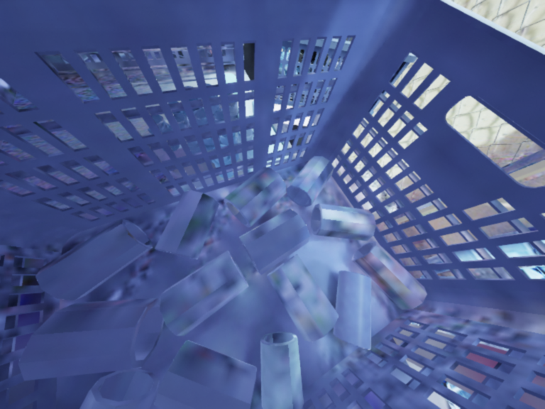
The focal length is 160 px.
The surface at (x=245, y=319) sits twenty centimetres from the camera.
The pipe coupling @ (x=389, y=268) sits twenty-one centimetres from the camera.
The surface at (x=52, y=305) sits eighteen centimetres from the camera.
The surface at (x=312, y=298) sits seventeen centimetres from the camera.
